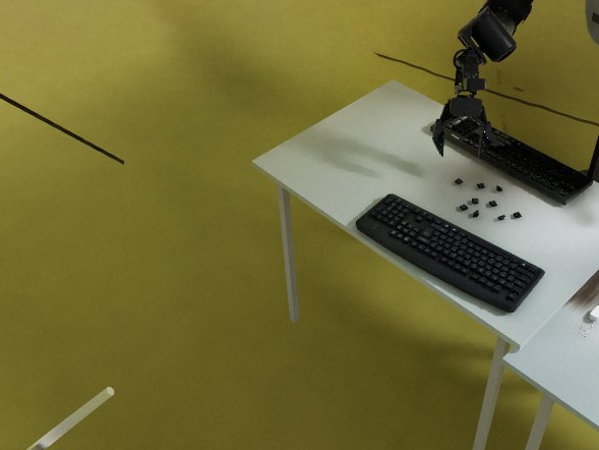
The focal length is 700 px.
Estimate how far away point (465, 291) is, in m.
1.60
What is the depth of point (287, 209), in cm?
209.0
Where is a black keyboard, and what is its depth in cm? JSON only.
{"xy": [458, 248], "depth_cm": 167.3}
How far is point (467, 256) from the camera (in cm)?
165.3
